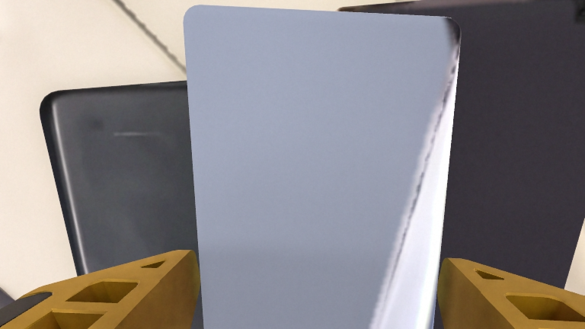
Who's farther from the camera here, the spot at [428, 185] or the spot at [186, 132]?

spot at [186, 132]

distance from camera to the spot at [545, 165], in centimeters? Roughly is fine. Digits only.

12

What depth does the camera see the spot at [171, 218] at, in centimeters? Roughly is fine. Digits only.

14

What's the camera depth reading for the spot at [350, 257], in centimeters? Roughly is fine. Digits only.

9

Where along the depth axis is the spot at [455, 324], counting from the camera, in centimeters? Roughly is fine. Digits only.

8

